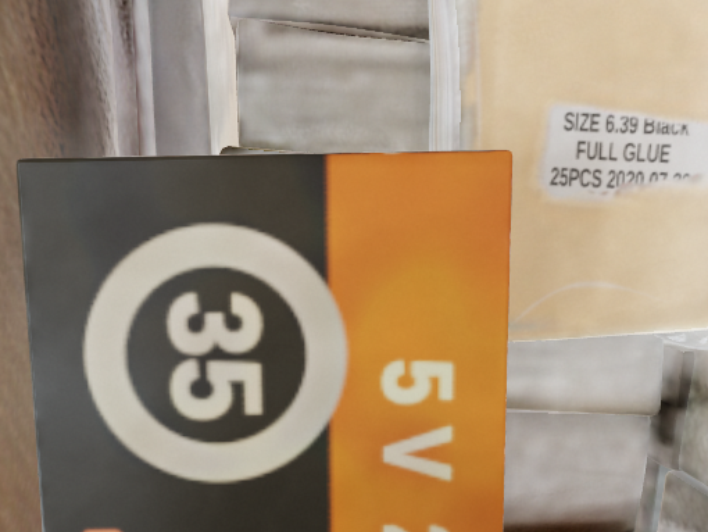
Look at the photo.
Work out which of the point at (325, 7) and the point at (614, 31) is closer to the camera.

Looks like the point at (614, 31).

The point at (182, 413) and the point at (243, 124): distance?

About 14.9 cm.

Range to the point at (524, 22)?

17.1 cm.

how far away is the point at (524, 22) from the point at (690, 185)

Estimated: 7.0 cm.

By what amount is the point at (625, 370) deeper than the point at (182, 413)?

By about 13.4 cm.

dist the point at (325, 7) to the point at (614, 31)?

Roughly 9.4 cm in a straight line.

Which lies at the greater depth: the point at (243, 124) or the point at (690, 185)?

Probably the point at (243, 124).

